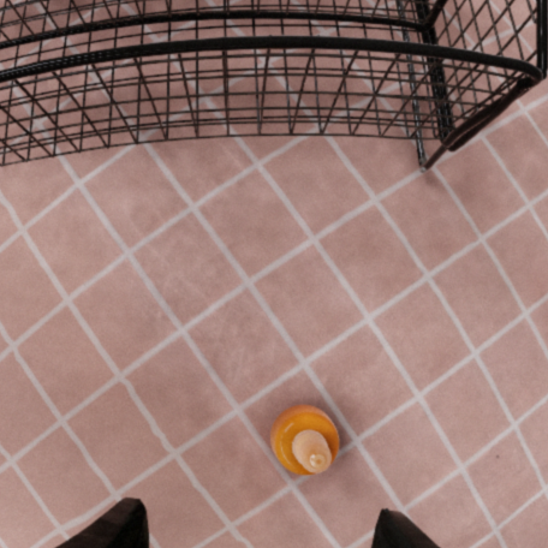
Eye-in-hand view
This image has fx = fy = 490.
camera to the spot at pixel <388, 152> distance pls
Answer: ~253 mm
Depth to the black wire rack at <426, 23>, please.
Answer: ~212 mm
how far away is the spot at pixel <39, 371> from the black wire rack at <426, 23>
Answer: ~257 mm
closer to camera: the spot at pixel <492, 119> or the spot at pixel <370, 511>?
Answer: The spot at pixel <492, 119>
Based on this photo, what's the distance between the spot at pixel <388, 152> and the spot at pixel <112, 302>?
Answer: ~161 mm
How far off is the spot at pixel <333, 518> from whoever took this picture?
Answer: ~227 mm
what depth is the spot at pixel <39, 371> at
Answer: ~229 mm
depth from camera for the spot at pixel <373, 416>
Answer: ~236 mm
